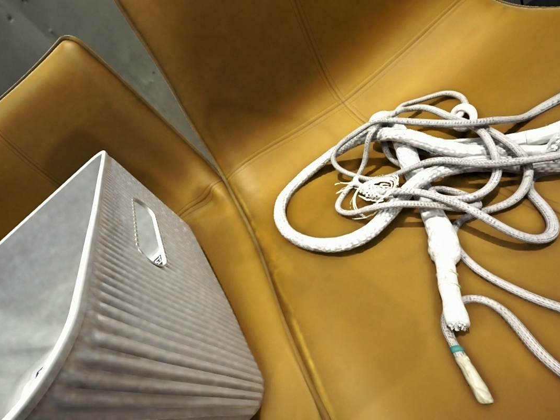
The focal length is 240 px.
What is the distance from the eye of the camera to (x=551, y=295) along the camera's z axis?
17.6 centimetres

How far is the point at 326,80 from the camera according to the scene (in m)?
0.361

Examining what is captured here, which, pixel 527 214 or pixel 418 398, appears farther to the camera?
pixel 527 214

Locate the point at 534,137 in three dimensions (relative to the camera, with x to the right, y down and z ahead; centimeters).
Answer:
(21.6, -6.2, 22.8)

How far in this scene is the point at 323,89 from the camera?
0.364 metres

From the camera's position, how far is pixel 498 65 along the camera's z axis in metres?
0.299

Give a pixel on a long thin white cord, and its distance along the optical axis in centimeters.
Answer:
[532,344], 15.9 centimeters

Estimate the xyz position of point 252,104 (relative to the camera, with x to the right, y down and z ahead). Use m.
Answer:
(-0.040, -0.146, 0.334)

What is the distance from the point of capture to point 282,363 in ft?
0.645

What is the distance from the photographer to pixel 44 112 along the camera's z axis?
0.284 meters

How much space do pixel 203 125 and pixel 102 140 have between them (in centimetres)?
14.6

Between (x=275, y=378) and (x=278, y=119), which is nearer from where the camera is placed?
(x=275, y=378)

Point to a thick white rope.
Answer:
(443, 239)

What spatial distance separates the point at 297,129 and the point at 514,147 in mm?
232

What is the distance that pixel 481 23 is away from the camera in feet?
1.060

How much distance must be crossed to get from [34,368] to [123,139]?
1.240 feet

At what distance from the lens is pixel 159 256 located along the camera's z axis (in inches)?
14.06

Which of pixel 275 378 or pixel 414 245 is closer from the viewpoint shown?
pixel 275 378

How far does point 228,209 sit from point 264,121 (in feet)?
0.449
